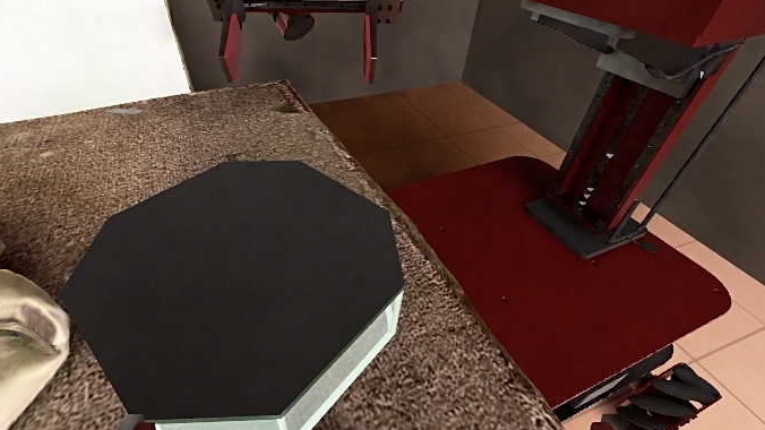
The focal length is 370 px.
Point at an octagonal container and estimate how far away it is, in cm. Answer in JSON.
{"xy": [179, 301], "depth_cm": 15.3}
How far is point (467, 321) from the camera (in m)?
0.191
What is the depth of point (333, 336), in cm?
14.1
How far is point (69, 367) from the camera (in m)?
0.172
